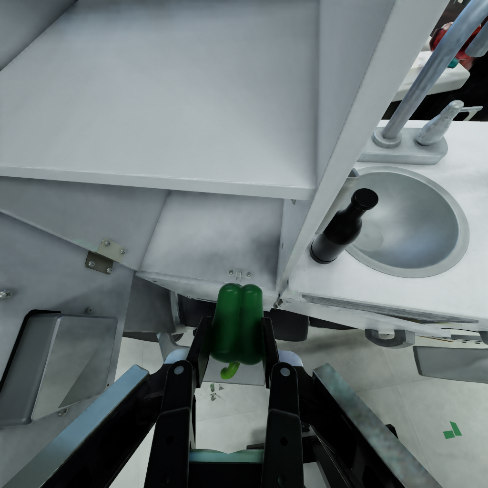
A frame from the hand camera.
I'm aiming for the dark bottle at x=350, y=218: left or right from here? Going by the photo, right.
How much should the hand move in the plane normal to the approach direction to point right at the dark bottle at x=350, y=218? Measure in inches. You'd move 3.5 in to the right and 3.0 in up.
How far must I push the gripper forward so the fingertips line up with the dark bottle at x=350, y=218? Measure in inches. Close to 1.2 in.
